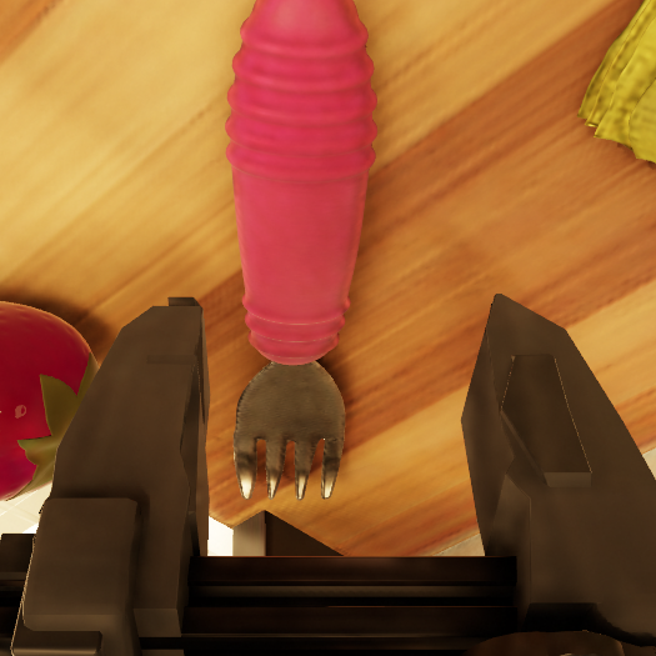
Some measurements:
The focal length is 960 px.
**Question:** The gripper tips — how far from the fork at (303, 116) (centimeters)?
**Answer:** About 3.6 cm

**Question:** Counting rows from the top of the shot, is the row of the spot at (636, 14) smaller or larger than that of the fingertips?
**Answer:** Smaller

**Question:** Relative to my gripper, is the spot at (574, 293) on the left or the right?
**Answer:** Right

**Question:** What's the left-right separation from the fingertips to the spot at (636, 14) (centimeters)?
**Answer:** 4.7 cm right

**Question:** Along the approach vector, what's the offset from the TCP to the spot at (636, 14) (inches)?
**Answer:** About 1.5 in

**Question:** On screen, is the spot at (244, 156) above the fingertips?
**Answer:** Yes

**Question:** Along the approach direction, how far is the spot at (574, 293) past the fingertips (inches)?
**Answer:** About 1.6 in

